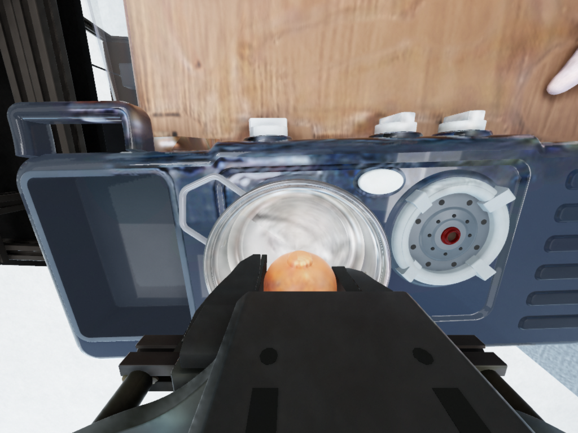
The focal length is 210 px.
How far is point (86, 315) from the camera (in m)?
0.17
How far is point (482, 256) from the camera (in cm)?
15.4
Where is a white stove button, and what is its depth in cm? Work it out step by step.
Pixel: (367, 180)
Edges: (357, 181), (403, 181)
Apparent size = 403 - 357 = 46 px
Real size ≈ 3.0 cm
Distance = focal length × real size / apparent size = 210 × 3.0 / 46 = 13.7 cm
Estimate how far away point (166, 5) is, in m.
0.15
